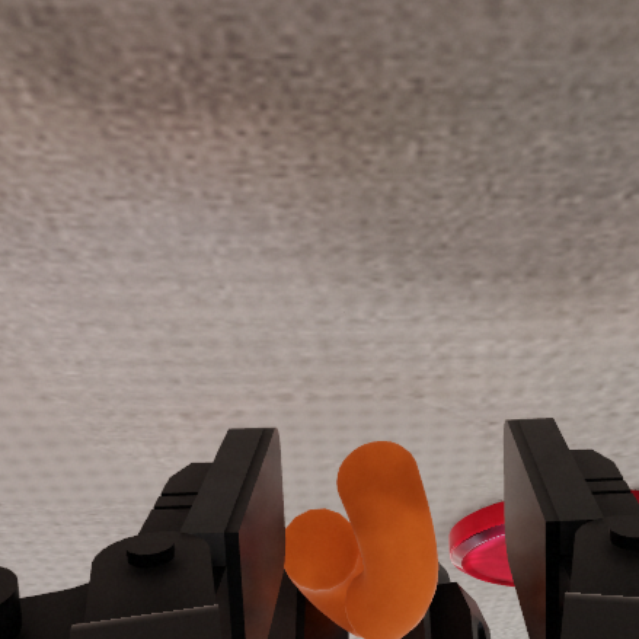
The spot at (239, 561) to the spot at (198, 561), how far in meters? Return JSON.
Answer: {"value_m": 0.010}
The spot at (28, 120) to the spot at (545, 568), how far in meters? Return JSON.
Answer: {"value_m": 0.143}
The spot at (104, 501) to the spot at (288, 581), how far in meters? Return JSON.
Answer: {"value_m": 0.229}
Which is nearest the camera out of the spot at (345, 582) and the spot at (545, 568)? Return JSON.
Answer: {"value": "spot at (545, 568)"}
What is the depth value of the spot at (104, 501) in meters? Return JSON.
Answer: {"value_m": 0.404}
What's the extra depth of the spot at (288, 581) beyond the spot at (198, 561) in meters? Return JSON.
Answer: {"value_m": 0.075}
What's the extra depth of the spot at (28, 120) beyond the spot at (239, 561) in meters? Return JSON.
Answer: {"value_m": 0.094}
